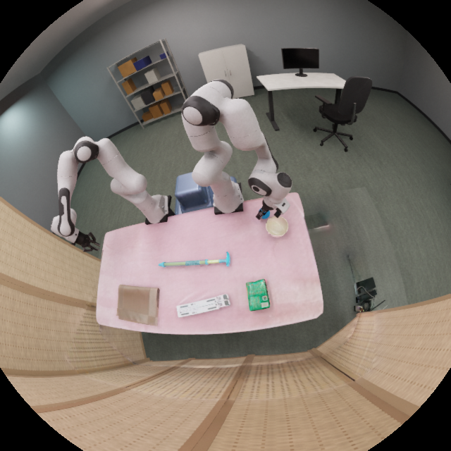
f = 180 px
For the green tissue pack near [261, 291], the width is 10 centimetres.
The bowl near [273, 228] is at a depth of 96 centimetres.
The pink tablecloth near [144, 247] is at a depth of 111 centimetres.
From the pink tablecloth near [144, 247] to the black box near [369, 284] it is 187 centimetres.
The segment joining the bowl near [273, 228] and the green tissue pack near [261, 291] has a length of 35 centimetres.
